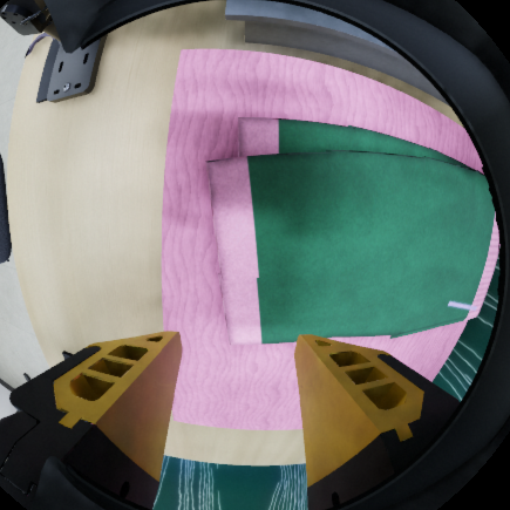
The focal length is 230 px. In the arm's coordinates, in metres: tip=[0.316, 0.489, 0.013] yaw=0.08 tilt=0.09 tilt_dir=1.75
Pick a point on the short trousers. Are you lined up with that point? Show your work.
Short trousers: at (301, 259)
Going straight down, the gripper lands at: (239, 284)
Gap right in the picture ≈ 0.040 m
Gap up in the picture ≈ 0.018 m
Picture right, in the arm's axes = (cos(yaw), sin(yaw)) = (cos(0.08), sin(0.08)) = (0.997, 0.080)
Picture up, in the arm's axes = (-sin(yaw), cos(yaw)) = (-0.080, 0.997)
Move = gap right × picture right + gap up × picture up = 0.040 × (0.997, 0.080) + 0.018 × (-0.080, 0.997) = (0.038, 0.021) m
New position = tip + move = (0.316, 0.489) + (0.038, 0.021) = (0.354, 0.510) m
Distance to move = √(0.038² + 0.021²) = 0.043 m
Lined up (within 0.02 m)? 0.043 ≥ 0.02, so no
